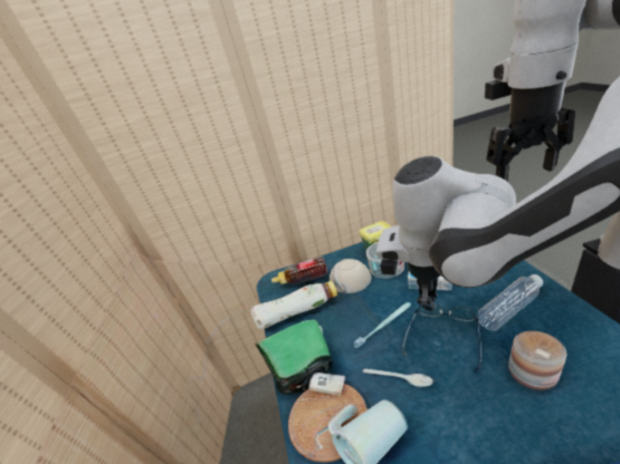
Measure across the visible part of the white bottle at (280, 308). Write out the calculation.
Actual span ≈ 20.0 cm
Endpoints: (253, 319), (328, 289)
Span in pixels = √((328 − 253)² + (319 − 289)²) = 81 px
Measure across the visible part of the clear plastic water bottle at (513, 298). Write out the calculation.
Actual span ≈ 15.8 cm
Endpoints: (481, 325), (535, 281)
Span in pixels = √((535 − 481)² + (325 − 281)²) = 70 px
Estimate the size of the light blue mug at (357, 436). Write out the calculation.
Actual span ≈ 12.2 cm
Endpoints: (340, 456), (388, 401)
Span in pixels = √((388 − 340)² + (456 − 401)²) = 73 px
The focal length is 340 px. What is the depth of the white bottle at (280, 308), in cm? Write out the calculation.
Distance = focal length × actual span ÷ span in pixels = 340 × 20.0 ÷ 81 = 84.0 cm
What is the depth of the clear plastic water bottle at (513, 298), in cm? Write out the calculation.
Distance = focal length × actual span ÷ span in pixels = 340 × 15.8 ÷ 70 = 76.7 cm
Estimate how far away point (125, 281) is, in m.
1.038
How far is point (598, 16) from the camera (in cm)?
46.4
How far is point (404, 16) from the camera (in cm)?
119.0
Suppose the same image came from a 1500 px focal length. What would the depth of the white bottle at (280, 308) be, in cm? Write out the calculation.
Distance = focal length × actual span ÷ span in pixels = 1500 × 20.0 ÷ 81 = 370.4 cm
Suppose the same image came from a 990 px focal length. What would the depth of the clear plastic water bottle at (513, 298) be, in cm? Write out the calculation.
Distance = focal length × actual span ÷ span in pixels = 990 × 15.8 ÷ 70 = 223.5 cm
